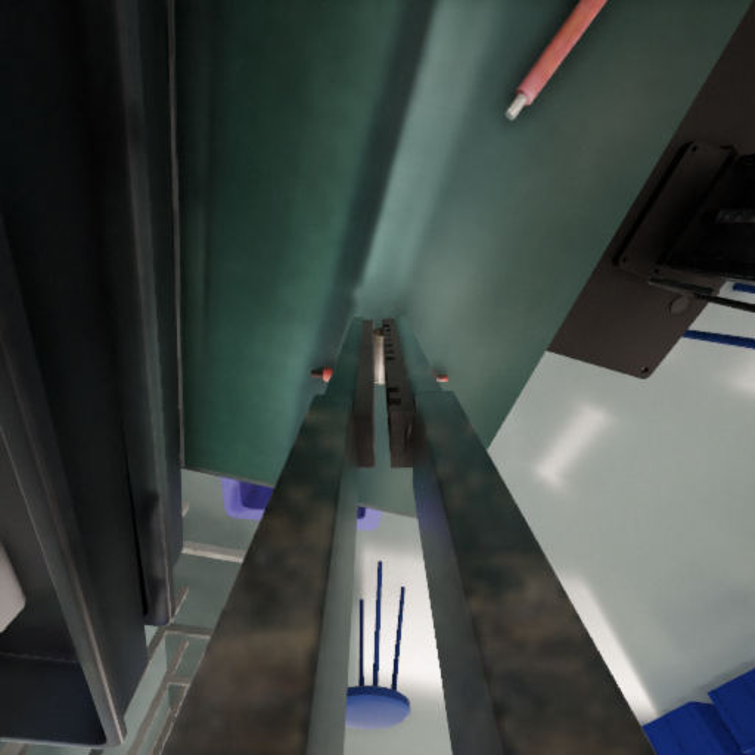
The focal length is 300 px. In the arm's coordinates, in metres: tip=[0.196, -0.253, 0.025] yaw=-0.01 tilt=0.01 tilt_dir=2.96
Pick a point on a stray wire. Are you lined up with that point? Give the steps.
Stray wire: at (581, 15)
Where the gripper would land: (379, 322)
Gap right in the picture ≈ 0.050 m
Gap up in the picture ≈ 0.076 m
Picture right, in the arm's axes = (cos(yaw), sin(yaw)) = (cos(-0.01), sin(-0.01)) = (1.000, -0.010)
Picture up, in the arm's axes = (-sin(yaw), cos(yaw)) = (0.010, 1.000)
Move = gap right × picture right + gap up × picture up = 0.050 × (1.000, -0.010) + 0.076 × (0.010, 1.000) = (0.051, 0.075) m
Goal = tip + move = (0.196, -0.253) + (0.051, 0.075) = (0.247, -0.178) m
Length of the move = √(0.051² + 0.075²) = 0.091 m
Lined up (within 0.02 m)? 0.091 ≥ 0.02, so no
